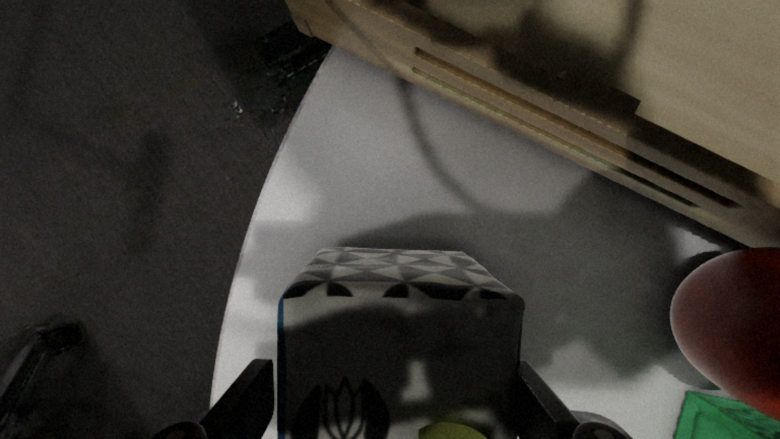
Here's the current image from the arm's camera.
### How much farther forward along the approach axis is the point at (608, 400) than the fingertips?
5.2 cm

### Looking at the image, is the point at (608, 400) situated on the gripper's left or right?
right

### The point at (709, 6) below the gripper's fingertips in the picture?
no

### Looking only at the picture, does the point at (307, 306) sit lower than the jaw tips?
no

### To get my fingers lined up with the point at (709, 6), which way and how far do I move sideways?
right: 16.6 cm

